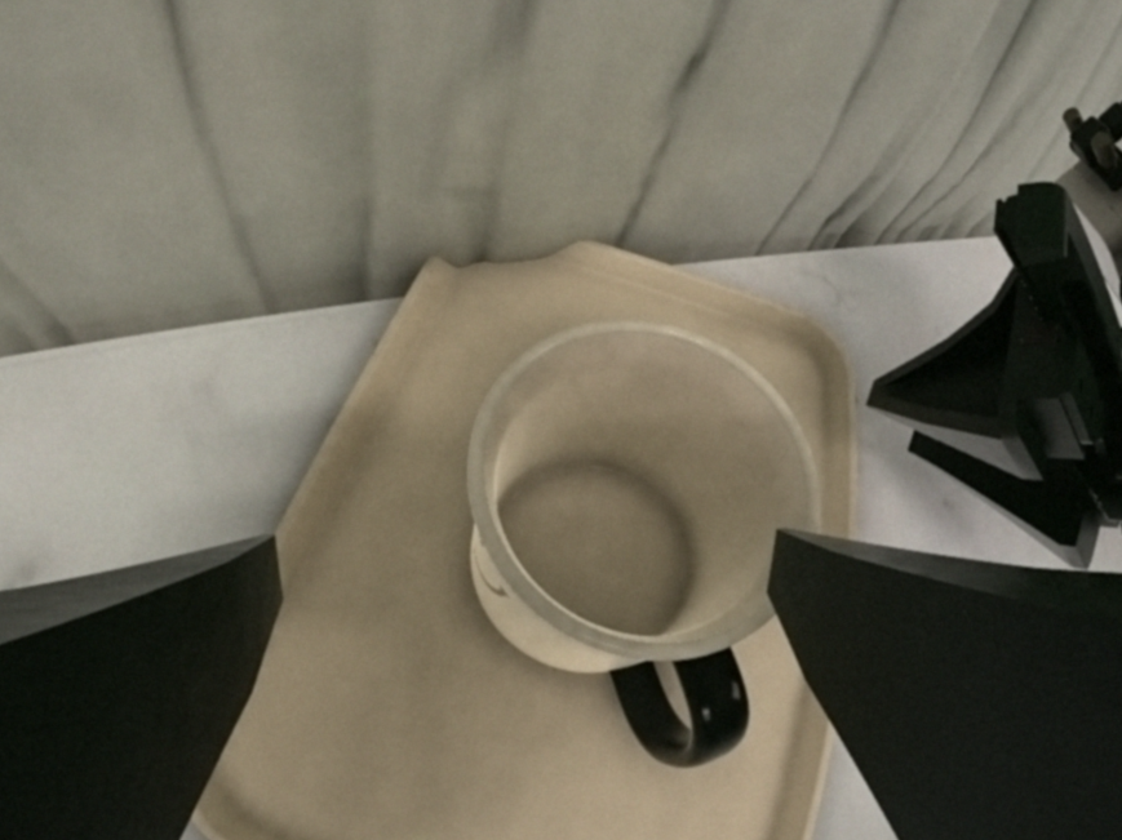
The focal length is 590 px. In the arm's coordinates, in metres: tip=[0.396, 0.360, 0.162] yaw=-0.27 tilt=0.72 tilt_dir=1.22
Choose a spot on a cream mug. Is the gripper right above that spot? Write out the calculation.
Cream mug: at (678, 458)
Going straight down, the gripper lands at: (481, 662)
Error right in the image ≈ 0.056 m
Error up in the image ≈ 0.055 m
Image right, in the arm's axes = (cos(yaw), sin(yaw)) = (cos(-0.27), sin(-0.27)) = (0.964, -0.267)
Image up, in the arm's axes = (-sin(yaw), cos(yaw)) = (0.267, 0.964)
Move = error right × image right + error up × image up = 0.056 × (0.964, -0.267) + 0.055 × (0.267, 0.964) = (0.069, 0.038) m
New position = tip + move = (0.396, 0.360) + (0.069, 0.038) = (0.465, 0.398) m
Length of the move = √(0.069² + 0.038²) = 0.079 m
Lined up (within 0.02 m)? 0.079 ≥ 0.02, so no
